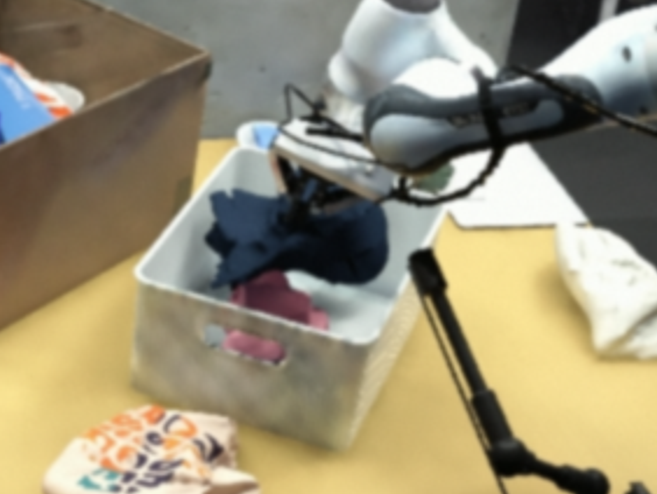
How far into the scene is the cream shirt near <110, 481>, counting from the camera, in m? A rough figure will do. Digits only.
2.1
How far into the scene is the white towel near <606, 287>, counting from the camera, in m? A rough figure will do. Digits only.
2.6
How far into the scene is the point at <355, 371>, counting from the camera, in m? A rough figure will do. Digits only.
2.2
